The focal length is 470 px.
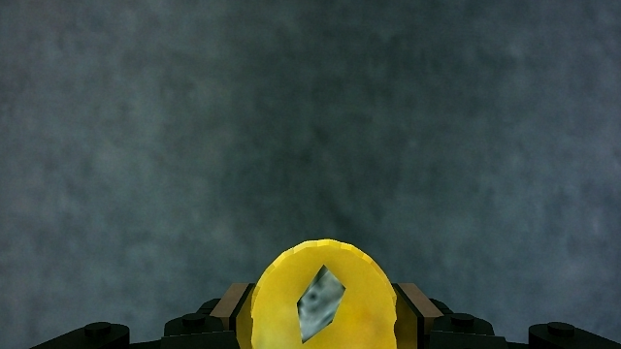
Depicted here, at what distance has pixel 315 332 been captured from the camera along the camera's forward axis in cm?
15.4

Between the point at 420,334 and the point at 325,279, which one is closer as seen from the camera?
the point at 420,334

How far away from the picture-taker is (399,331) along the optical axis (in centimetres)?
13.1

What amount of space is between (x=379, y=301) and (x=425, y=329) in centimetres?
3.8

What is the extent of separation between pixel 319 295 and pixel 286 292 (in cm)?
1.1

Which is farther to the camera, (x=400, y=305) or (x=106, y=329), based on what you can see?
(x=400, y=305)

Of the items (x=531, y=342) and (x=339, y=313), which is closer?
(x=531, y=342)

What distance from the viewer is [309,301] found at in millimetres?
150

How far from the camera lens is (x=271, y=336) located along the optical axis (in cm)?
14.8

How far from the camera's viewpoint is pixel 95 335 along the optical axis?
9.3 cm

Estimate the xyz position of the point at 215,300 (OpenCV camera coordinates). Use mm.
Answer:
(-28, 37, 138)

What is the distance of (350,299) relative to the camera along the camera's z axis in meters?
0.155

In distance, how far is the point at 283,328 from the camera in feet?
0.501

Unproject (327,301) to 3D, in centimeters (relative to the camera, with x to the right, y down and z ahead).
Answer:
(0.5, 4.0, 15.1)

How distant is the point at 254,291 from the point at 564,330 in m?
0.078

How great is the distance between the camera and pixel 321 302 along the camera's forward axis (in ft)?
0.493

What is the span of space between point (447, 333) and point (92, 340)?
6.6cm
